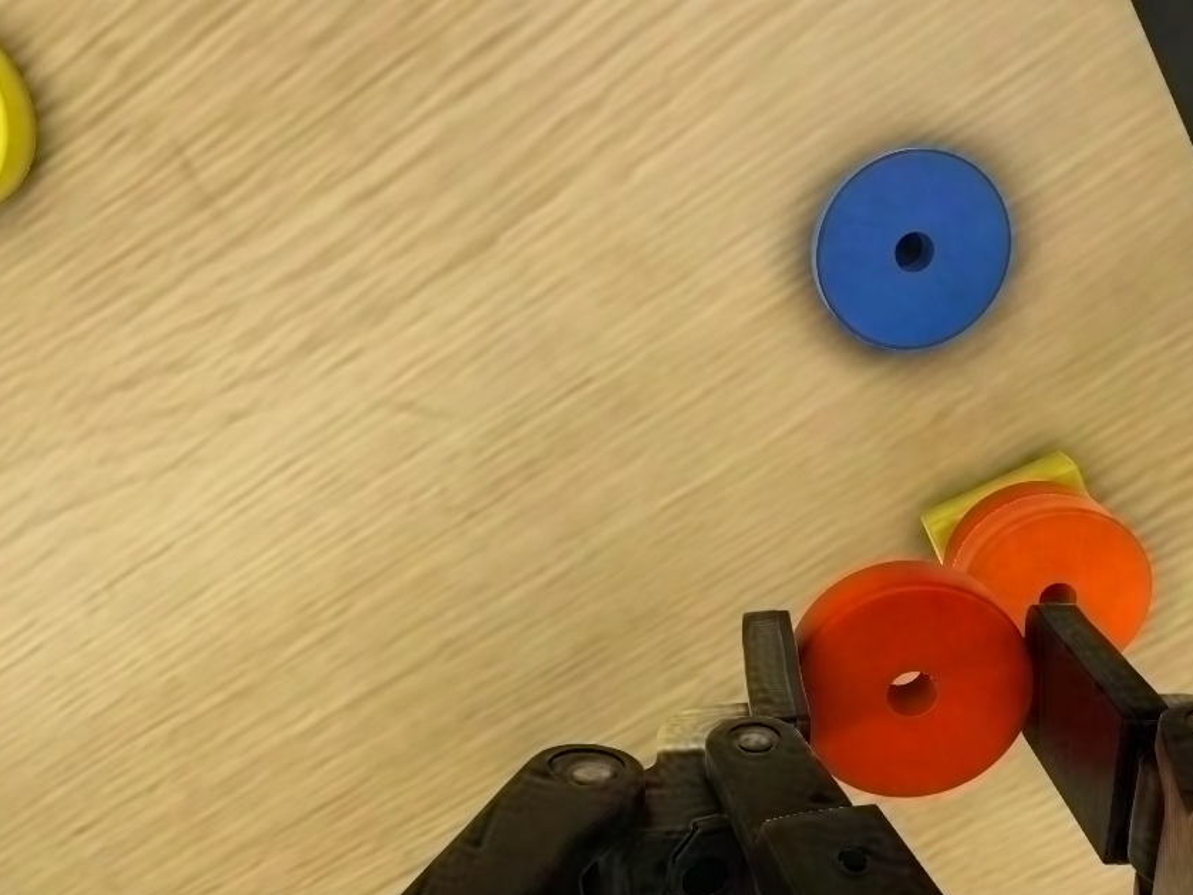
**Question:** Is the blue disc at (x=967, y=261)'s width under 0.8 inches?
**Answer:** Nope.

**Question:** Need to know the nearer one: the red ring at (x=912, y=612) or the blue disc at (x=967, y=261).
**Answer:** The red ring.

